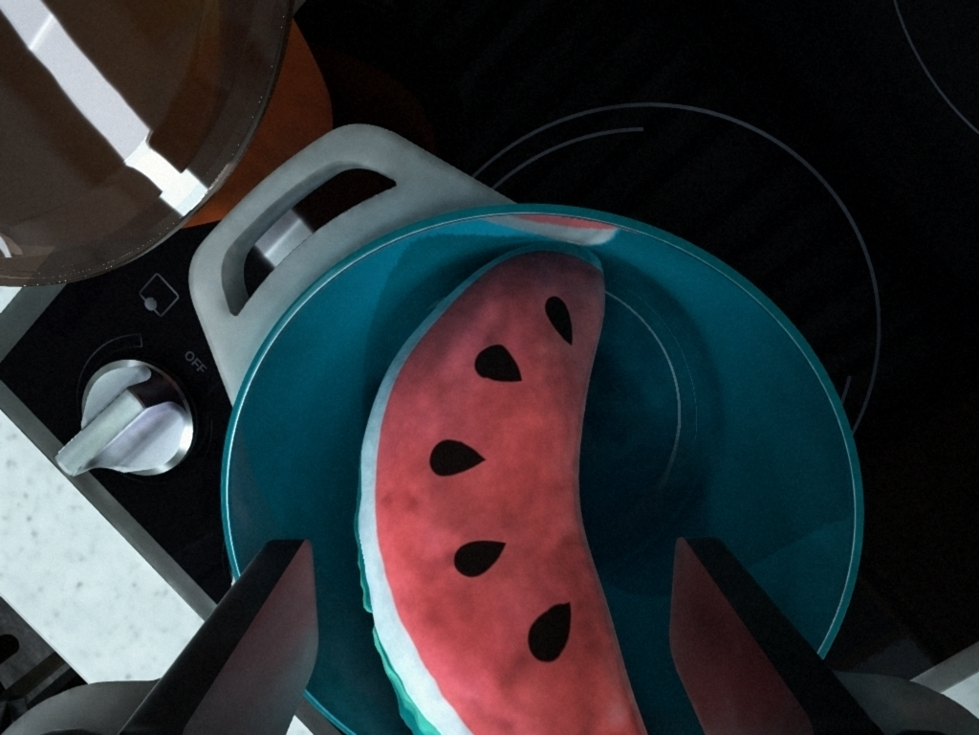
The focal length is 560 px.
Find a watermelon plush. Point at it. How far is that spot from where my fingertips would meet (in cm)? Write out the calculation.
Where the fingertips would meet: pixel (495, 581), depth ≈ 9.2 cm
Watermelon plush: pixel (449, 416), depth ≈ 11.6 cm
Ahead = object depth − fingertip depth = 11.6 − 9.2 = 2.4 cm
Right of the fingertips ≈ -0.9 cm
Down from the fingertips ≈ -2.5 cm
Total distance = √(ahead² + right² + down²) = √(2.4² + (-0.9)² + (-2.5)²) = 3.6 cm
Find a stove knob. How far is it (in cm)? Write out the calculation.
Position in the image: (158, 427)
Edges: (82, 418), (197, 415)
Apparent size = √((197 − 82)² + (418 − 415)²) = 115 px
Physical size ≈ 4.1 cm
Distance from the camera = focal length × physical size / apparent size = 560 × 4.1 / 115 = 20.0 cm
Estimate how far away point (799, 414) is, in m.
0.104
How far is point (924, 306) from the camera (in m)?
0.158
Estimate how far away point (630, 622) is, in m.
0.148
